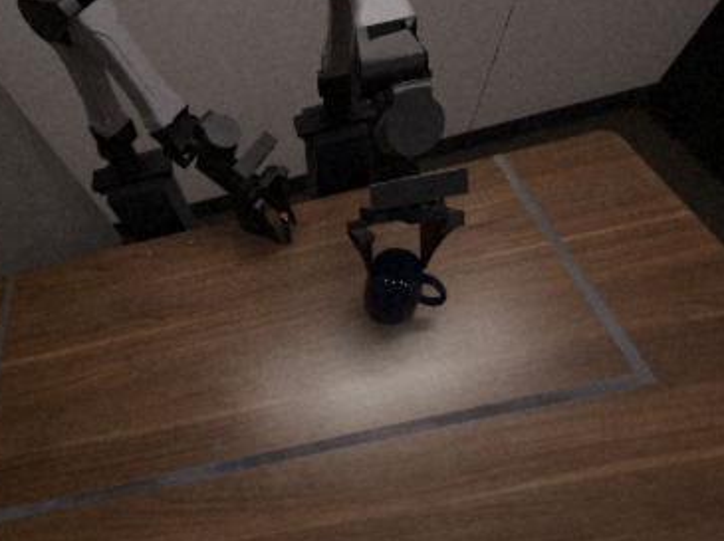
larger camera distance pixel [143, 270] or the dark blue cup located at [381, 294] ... pixel [143, 270]
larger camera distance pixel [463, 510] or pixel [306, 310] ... pixel [306, 310]
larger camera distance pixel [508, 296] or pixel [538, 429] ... pixel [508, 296]
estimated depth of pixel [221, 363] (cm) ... 61
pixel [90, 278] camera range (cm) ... 67
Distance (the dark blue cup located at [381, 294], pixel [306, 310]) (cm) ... 16
